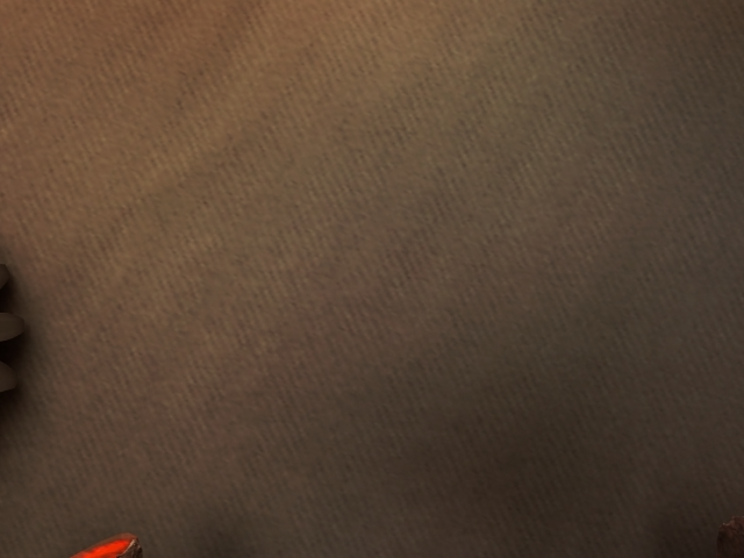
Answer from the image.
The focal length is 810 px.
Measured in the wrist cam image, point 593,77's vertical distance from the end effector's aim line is 0.06 metres up.
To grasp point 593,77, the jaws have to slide right.
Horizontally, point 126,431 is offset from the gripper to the left.
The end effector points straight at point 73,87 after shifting 0.05 metres left and 0.05 metres up.
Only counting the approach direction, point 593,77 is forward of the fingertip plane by 0.05 metres.
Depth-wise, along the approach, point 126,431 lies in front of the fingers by 0.03 metres.
